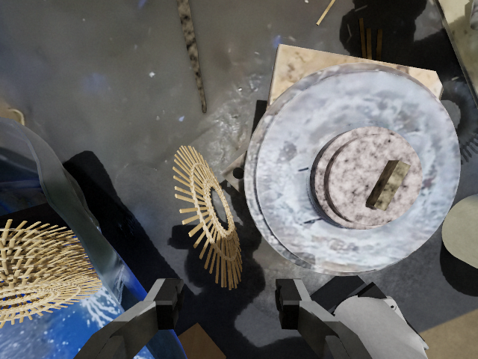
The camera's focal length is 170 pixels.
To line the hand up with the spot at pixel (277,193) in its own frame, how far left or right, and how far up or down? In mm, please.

right by 46, up by 39

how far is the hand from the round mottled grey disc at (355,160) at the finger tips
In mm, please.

144

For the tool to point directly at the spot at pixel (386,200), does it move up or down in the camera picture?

up

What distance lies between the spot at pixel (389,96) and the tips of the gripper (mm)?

220

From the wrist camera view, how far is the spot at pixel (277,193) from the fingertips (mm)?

99

